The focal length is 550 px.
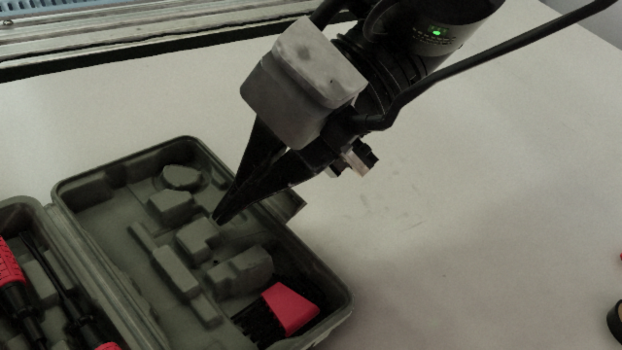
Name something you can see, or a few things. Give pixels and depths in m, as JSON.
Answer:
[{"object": "red screwdriver", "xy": [92, 333], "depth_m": 0.308}]

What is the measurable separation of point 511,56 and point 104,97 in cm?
48.9

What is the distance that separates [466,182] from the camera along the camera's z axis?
49.7 centimetres

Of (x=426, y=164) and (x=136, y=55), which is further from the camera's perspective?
(x=136, y=55)

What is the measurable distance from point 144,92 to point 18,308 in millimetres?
252

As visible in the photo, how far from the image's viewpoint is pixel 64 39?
548mm

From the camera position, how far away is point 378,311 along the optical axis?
380 millimetres

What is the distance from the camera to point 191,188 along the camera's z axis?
0.422 m

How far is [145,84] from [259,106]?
0.310 meters

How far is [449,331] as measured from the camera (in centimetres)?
37.8

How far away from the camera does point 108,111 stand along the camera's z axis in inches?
19.08

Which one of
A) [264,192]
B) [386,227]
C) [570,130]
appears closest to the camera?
[264,192]

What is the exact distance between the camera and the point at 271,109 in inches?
9.65

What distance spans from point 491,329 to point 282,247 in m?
0.159

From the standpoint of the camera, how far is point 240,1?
26.45 inches

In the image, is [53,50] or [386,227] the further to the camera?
[53,50]

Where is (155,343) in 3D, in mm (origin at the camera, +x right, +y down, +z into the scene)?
(-89, 96, 312)

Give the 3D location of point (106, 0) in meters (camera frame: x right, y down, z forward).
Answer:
(-0.230, -0.196, 0.614)
